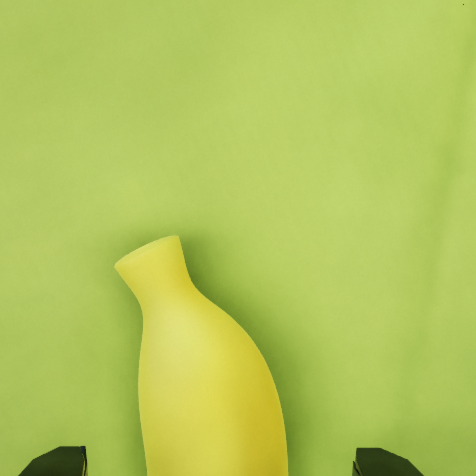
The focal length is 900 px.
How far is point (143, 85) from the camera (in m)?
0.189
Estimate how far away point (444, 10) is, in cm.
18.2
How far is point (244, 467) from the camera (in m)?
0.187
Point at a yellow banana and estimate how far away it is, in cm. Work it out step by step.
Location: (190, 359)
Endpoints: (140, 411), (278, 400)
Size in the image = √((278 - 140)² + (411 - 400)²) = 138 px
Actual size ≈ 3.0 cm
Distance from the camera = focal length × actual size / size in the image = 900 × 3.0 / 138 = 19.6 cm
